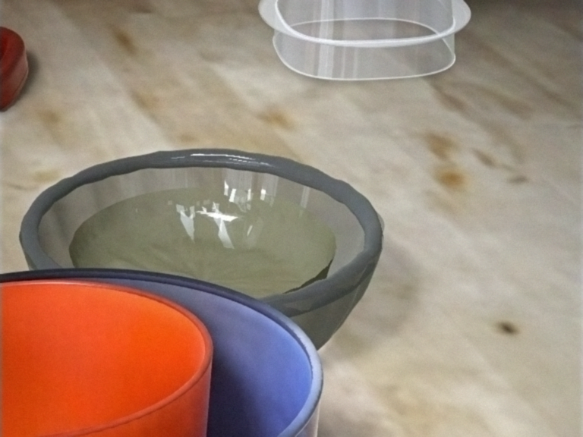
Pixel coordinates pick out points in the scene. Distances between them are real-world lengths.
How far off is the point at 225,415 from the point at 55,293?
4.5 cm

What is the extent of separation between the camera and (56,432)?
15.93 inches

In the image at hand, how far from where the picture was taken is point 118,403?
0.400m

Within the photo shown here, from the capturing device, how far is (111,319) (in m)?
0.398

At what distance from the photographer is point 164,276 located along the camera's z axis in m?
0.410

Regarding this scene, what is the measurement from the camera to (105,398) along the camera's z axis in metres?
0.401

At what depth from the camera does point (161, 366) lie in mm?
392

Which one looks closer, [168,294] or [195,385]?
[195,385]

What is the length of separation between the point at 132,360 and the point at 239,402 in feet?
0.082

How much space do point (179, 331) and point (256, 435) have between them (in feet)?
0.103

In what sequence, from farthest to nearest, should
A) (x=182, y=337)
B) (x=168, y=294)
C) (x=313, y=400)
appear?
(x=168, y=294), (x=182, y=337), (x=313, y=400)

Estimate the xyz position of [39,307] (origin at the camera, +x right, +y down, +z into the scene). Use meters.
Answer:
(-0.053, 0.019, 0.401)

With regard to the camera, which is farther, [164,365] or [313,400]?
[164,365]

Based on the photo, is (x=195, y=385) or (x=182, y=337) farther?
(x=182, y=337)

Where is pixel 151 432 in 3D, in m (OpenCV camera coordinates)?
(-0.025, 0.039, 0.346)

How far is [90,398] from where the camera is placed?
402 mm

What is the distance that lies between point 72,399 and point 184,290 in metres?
0.033

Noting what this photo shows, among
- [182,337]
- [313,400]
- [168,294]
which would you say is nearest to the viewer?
[313,400]

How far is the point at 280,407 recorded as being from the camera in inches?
15.41

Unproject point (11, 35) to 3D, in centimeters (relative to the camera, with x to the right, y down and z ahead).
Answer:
(-9.6, -6.3, 65.7)

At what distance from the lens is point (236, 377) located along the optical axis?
404 mm

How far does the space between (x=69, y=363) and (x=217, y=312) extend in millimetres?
33

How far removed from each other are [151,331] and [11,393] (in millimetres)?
34
